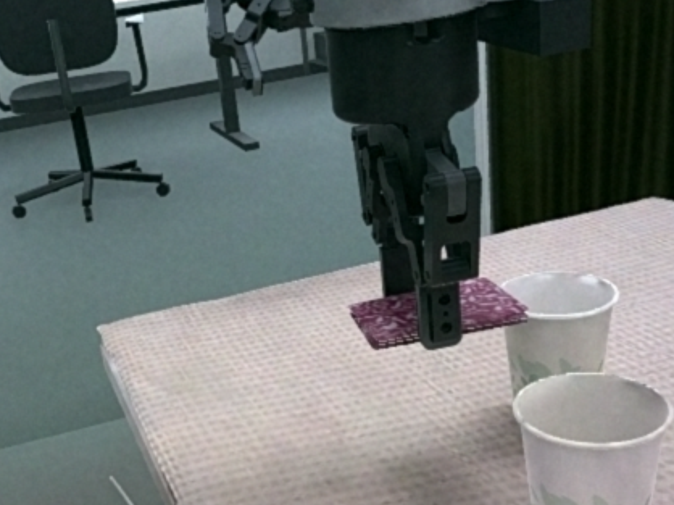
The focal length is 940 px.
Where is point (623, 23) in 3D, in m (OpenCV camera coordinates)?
(0.354, -0.284, 1.257)

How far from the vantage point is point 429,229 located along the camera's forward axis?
46.1 centimetres

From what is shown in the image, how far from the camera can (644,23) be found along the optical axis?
4.052 feet

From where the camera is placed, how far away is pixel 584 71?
4.320ft

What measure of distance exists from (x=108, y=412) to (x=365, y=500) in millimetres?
1647

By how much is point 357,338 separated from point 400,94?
34.6 cm

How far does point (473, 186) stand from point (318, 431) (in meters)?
0.253

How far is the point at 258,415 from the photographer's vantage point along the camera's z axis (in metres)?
0.668

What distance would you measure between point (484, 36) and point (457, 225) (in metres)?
0.122

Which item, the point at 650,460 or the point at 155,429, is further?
the point at 155,429

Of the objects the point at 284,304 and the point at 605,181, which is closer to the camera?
the point at 284,304

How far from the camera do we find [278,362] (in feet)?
2.450

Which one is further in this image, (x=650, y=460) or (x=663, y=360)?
(x=663, y=360)

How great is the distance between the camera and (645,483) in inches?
17.95

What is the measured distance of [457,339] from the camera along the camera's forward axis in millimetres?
514

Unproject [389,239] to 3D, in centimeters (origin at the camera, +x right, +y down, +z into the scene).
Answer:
(3.0, -0.7, 55.7)

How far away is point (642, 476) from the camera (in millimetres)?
452
